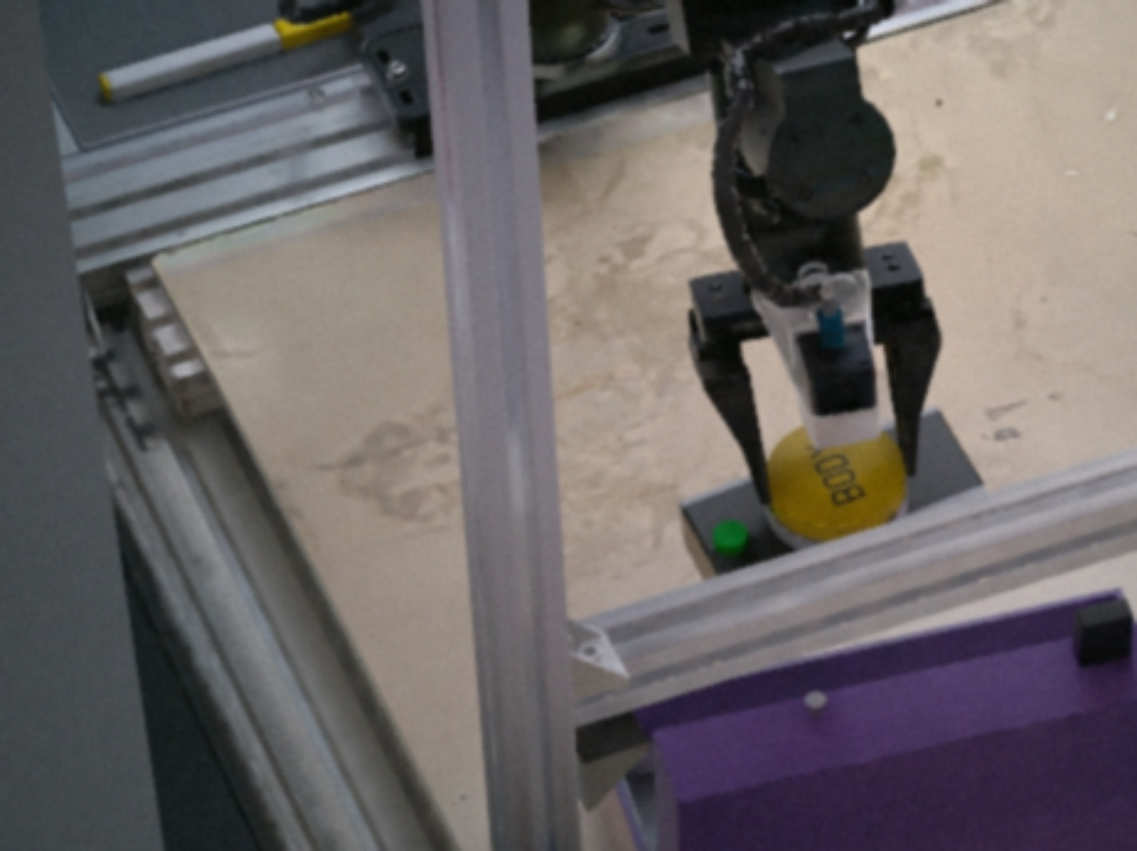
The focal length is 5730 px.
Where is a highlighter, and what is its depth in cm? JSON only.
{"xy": [264, 45], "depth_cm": 311.2}
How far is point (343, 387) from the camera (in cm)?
293.4
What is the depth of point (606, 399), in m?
2.922
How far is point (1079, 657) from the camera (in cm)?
252.3
